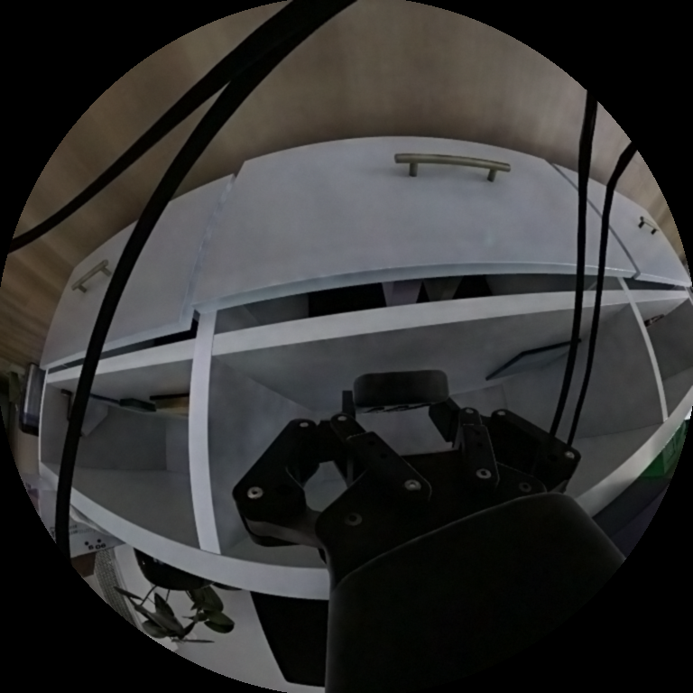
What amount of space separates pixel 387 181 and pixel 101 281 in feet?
1.43

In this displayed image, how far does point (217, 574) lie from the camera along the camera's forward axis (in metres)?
0.12

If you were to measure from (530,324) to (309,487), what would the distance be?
0.44m

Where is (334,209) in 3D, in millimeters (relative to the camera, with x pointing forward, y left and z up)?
(184, 10, 116)

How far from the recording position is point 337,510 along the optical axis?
0.06m

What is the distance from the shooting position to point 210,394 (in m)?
0.18

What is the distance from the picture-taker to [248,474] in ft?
0.24

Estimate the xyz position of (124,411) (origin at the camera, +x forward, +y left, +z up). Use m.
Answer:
(0.460, 0.621, -0.181)

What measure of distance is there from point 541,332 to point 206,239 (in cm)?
40.2

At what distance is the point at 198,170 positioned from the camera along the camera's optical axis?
32.8cm

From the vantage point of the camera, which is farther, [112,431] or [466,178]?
[112,431]

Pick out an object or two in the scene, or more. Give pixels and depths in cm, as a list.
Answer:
- potted plant (208, 583): 29.3 cm
- thin rectangular slab (529, 359): 30.8 cm
- tan slab (177, 405): 29.0 cm

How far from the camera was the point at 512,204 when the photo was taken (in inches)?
6.98

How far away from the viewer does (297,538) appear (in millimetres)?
59

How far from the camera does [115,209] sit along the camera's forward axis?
31.7cm

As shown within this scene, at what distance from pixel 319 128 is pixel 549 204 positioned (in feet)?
1.26

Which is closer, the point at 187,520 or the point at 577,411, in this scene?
the point at 577,411

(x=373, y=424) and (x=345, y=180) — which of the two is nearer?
(x=345, y=180)
